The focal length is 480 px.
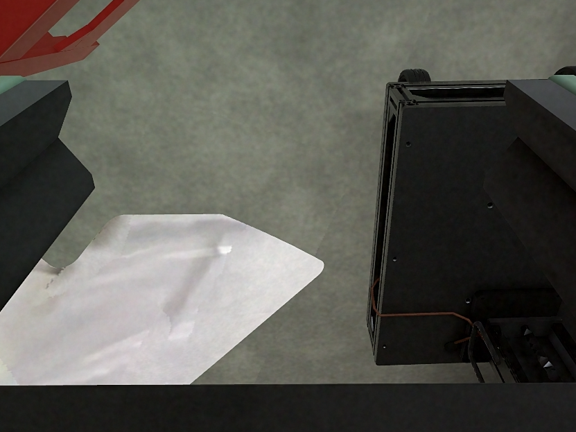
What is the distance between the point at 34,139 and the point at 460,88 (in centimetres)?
83.2

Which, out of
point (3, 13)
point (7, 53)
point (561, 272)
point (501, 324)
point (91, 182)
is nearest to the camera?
point (561, 272)

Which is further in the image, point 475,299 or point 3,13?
point 475,299

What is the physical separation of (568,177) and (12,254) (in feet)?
0.27

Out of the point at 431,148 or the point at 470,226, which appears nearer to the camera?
the point at 431,148

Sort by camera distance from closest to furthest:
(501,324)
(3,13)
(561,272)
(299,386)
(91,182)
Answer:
(299,386) → (561,272) → (91,182) → (3,13) → (501,324)

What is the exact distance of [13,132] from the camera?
68 millimetres

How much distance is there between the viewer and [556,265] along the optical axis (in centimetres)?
6.7

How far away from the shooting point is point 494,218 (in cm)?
83.6

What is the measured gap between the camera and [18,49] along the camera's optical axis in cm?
64.9

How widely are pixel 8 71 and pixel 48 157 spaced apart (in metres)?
0.74

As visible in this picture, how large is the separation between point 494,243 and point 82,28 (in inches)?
32.66

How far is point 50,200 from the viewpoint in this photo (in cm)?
8.1

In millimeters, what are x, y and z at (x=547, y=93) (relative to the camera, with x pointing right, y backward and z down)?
(42, -76, -20)

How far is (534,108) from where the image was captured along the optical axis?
7.3 centimetres

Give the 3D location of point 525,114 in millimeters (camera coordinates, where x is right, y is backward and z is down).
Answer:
(38, -76, -16)

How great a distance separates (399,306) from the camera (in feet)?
3.09

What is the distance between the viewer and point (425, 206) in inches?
32.34

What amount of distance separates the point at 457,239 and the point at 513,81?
32.45 inches

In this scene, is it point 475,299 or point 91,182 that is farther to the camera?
point 475,299

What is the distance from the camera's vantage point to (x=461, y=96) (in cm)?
82.7

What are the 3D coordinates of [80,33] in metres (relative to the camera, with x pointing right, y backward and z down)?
(-0.364, -0.849, -0.319)

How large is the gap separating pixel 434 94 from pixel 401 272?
1.072ft
